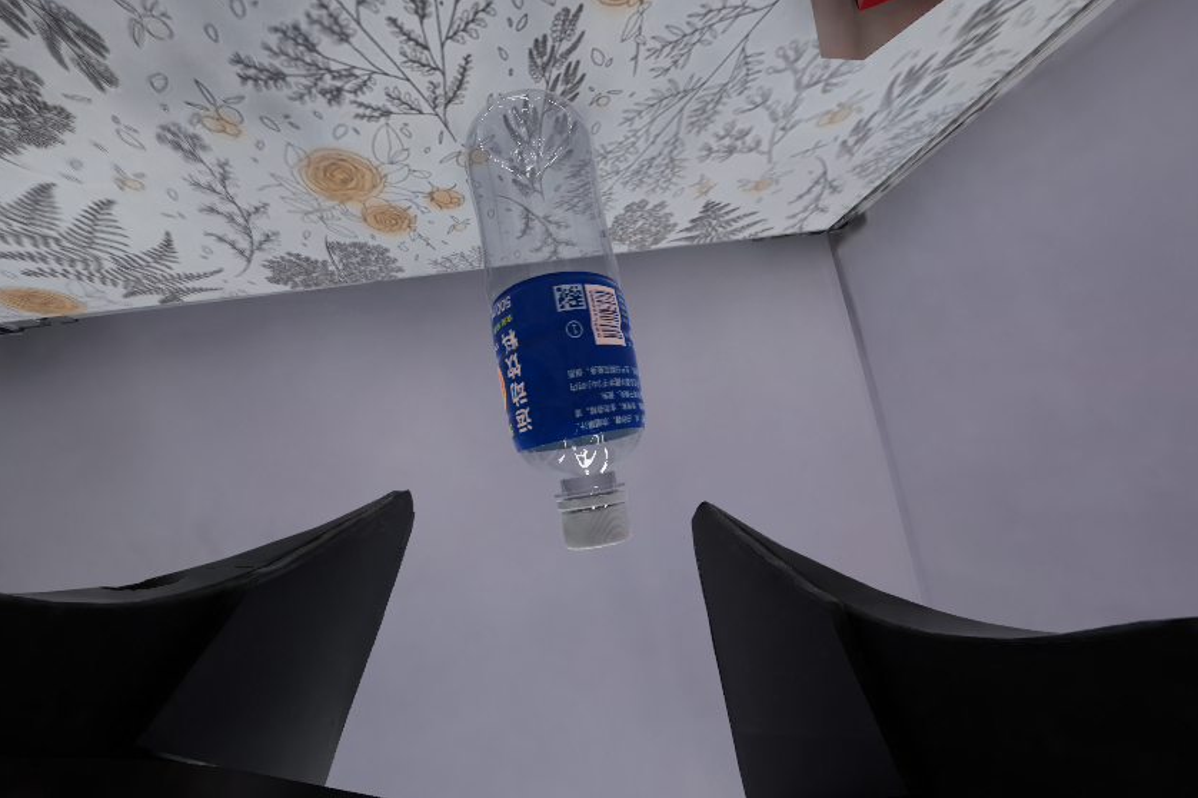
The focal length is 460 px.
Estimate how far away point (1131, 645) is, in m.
0.039
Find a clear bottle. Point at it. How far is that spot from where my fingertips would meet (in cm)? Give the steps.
Where the fingertips would meet: at (551, 483), depth ≈ 14.2 cm
Clear bottle: at (513, 160), depth ≈ 19.6 cm
Forward = object depth − fingertip depth = 19.6 − 14.2 = 5.4 cm
Right of the fingertips ≈ -1.8 cm
Down from the fingertips ≈ -13.1 cm
Distance = √(forward² + right² + down²) = √(5.4² + (-1.8)² + (-13.1)²) = 14.3 cm
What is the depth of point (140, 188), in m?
0.222
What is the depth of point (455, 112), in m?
0.211
